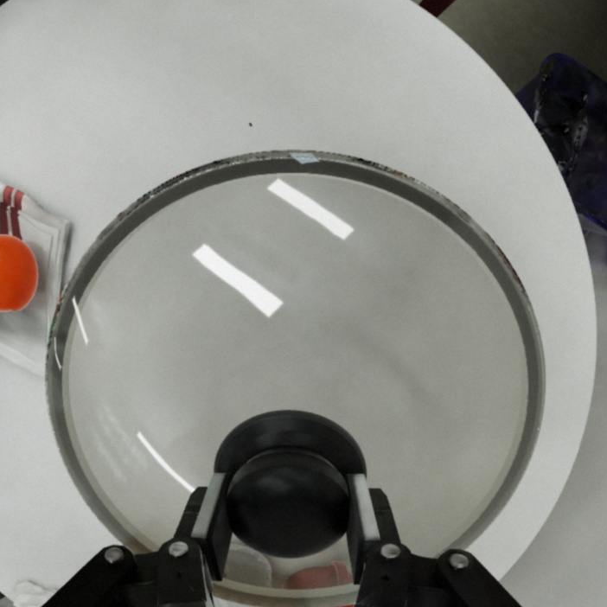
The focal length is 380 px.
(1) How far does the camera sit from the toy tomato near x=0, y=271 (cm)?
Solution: 19.9 centimeters
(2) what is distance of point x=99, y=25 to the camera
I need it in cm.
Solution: 22.0 centimeters
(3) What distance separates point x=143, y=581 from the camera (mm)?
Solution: 77 millimeters
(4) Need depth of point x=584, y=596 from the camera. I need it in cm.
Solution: 32.6 centimeters
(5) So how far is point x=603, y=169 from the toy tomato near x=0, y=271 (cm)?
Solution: 117.1 centimeters
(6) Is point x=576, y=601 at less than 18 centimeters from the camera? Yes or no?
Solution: no
